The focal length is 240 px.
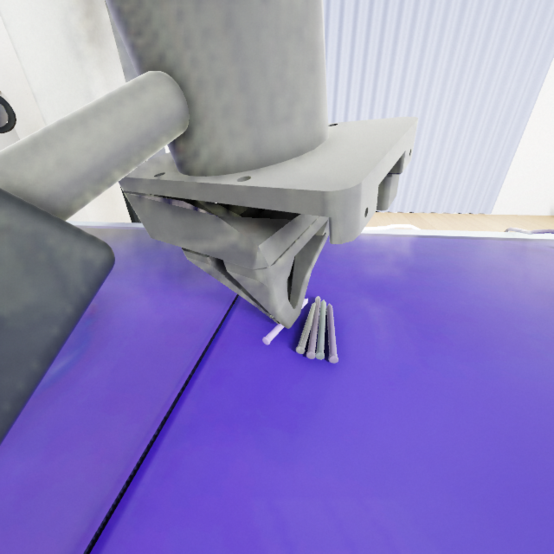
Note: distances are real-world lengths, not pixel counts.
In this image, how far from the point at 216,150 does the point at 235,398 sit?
10.0cm

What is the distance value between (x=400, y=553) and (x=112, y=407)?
11.7 centimetres

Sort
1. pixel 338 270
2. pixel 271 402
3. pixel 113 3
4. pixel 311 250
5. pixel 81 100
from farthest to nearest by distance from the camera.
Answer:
pixel 81 100
pixel 338 270
pixel 311 250
pixel 271 402
pixel 113 3

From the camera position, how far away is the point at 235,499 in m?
0.078

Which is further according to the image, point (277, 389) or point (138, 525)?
point (277, 389)

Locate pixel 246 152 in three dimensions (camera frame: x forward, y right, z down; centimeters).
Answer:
(6.6, -0.8, -3.4)

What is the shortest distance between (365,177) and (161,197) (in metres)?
0.068

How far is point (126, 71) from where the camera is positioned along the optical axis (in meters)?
0.555

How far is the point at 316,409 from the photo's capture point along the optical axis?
4.11 inches

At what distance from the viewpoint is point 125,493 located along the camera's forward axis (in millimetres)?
81

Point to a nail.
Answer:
(318, 355)

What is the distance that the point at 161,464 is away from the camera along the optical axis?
88 mm

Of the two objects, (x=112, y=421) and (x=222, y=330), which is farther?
(x=222, y=330)

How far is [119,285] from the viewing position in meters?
0.204

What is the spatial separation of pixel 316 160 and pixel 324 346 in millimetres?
102

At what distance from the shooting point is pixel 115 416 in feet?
0.341

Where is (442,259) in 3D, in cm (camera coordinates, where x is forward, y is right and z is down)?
(23.3, 16.0, -1.7)

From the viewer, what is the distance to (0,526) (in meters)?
0.074
